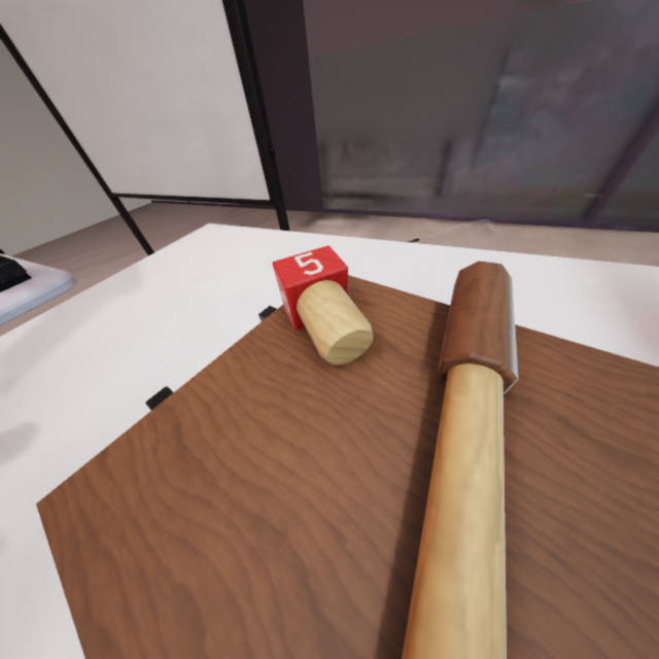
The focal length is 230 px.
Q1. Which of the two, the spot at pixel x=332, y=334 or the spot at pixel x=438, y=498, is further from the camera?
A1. The spot at pixel x=332, y=334

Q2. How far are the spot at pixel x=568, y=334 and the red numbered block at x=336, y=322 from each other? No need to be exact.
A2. 9 in

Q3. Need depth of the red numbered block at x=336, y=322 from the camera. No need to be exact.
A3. 3 in

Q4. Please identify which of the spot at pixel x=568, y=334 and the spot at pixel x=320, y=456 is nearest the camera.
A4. The spot at pixel x=320, y=456

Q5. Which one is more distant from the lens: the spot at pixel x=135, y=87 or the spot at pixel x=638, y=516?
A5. The spot at pixel x=135, y=87

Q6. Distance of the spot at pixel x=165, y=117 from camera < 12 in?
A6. No

